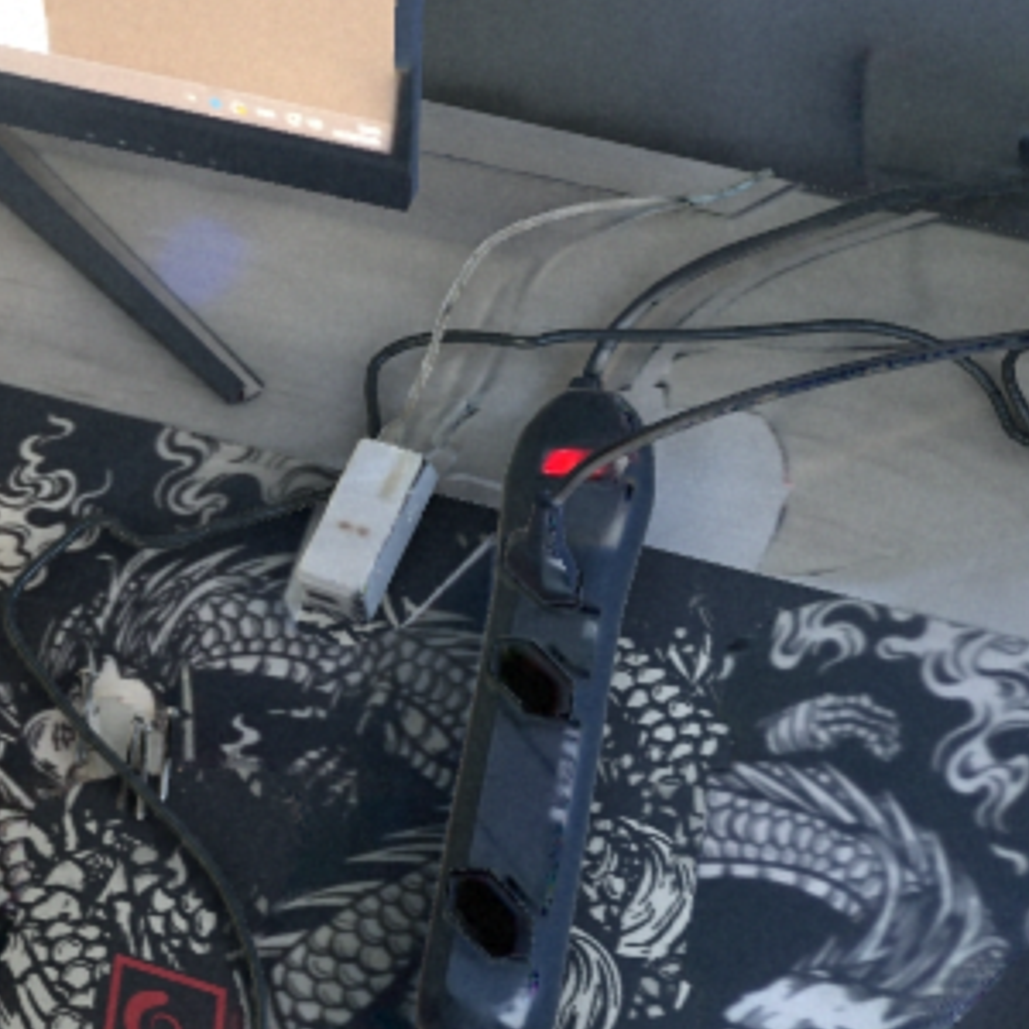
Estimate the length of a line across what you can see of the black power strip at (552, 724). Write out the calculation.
Real size ≈ 4.5 cm
Endpoints: (470, 709), (602, 734)
Size in pixels = √((602 - 470)² + (734 - 709)²) = 134 px
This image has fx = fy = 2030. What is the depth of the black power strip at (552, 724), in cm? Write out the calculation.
Distance from the camera = focal length × real size / size in pixels = 2030 × 4.5 / 134 = 68.2 cm
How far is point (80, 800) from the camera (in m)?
0.715
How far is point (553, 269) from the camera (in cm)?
82.8
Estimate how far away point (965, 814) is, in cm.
69.8
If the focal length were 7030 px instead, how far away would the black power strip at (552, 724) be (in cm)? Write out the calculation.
Distance from the camera = focal length × real size / size in pixels = 7030 × 4.5 / 134 = 236.1 cm
